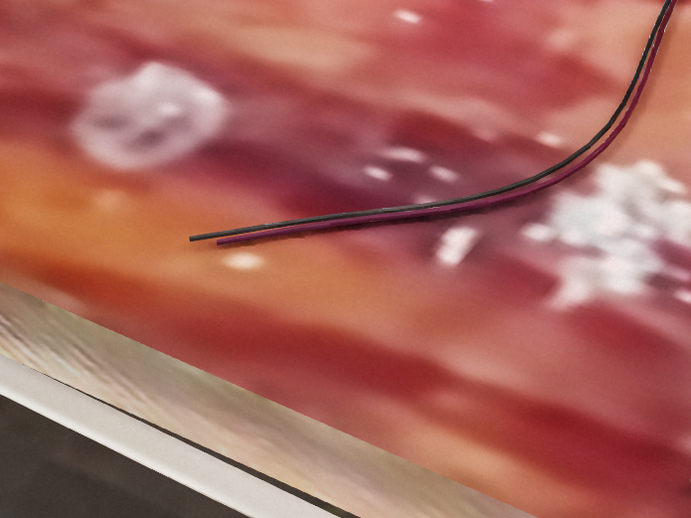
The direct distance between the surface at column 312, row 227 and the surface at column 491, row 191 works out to 0.026 m.
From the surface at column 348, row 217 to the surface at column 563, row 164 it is 0.032 m.
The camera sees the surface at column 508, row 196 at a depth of 0.418 m.
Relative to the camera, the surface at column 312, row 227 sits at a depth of 0.417 m.
